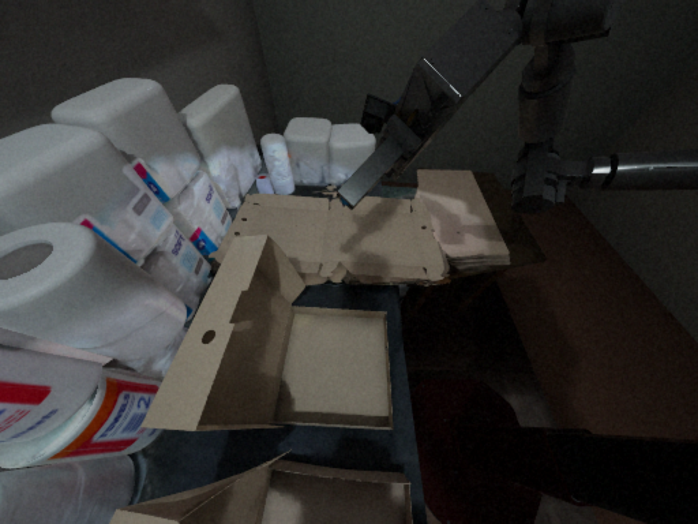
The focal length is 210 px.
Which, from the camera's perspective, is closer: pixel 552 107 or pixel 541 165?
pixel 552 107

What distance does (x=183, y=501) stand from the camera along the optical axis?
0.18 m

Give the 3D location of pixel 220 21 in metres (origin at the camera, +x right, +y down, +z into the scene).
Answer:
(-0.734, -1.370, 1.222)

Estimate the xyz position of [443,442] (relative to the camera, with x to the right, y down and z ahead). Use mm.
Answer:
(423, 807, 958)

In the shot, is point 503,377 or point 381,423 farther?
point 503,377

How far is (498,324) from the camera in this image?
5.350 ft

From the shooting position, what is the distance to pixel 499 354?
4.924 ft

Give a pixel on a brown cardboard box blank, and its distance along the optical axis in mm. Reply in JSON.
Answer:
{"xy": [304, 229], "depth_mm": 707}

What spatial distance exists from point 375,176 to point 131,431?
557 mm

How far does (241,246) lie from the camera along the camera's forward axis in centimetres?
32.6

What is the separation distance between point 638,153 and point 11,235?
840mm

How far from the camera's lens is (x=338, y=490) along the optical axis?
0.38 meters

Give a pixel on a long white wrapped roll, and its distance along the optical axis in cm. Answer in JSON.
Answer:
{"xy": [281, 168], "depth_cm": 77.2}

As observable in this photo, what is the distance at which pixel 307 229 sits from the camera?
0.71 m

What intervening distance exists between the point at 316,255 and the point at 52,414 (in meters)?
0.51

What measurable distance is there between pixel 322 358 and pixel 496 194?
132.5 cm

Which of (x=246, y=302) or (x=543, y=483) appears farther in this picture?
(x=543, y=483)

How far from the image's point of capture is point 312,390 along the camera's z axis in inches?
18.60

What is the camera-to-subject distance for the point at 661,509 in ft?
1.18
